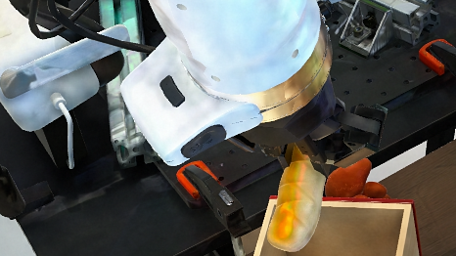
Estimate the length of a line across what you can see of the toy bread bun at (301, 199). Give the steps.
Real size ≈ 3.3 cm
Opposite edges: (278, 194), (321, 205)
Apparent size = √((321 - 278)² + (205 - 194)²) = 44 px
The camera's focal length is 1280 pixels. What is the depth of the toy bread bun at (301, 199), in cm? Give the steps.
Depth = focal length · real size / apparent size = 1280 · 3.3 / 44 = 96.0 cm
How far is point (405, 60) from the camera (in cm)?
124.0
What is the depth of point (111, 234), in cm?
117.1
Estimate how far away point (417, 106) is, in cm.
120.4
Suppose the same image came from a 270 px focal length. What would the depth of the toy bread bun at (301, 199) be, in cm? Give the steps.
Depth = focal length · real size / apparent size = 270 · 3.3 / 44 = 20.2 cm
